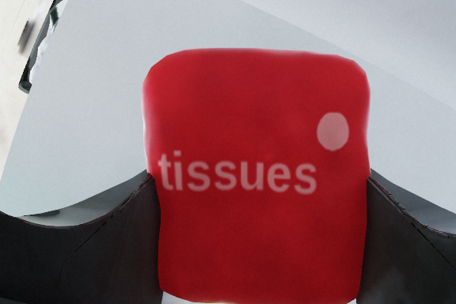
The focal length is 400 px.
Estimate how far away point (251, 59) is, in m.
0.112
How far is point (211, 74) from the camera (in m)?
0.110
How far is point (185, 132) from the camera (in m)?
0.111
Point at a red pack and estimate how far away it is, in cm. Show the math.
Location: (244, 237)
Opposite edges: (155, 179), (366, 179)
Span in pixels = 366 − 155 = 211 px
Actual span ≈ 6.2 cm
Distance from the camera = focal length × actual span / span in pixels = 400 × 6.2 / 211 = 11.8 cm
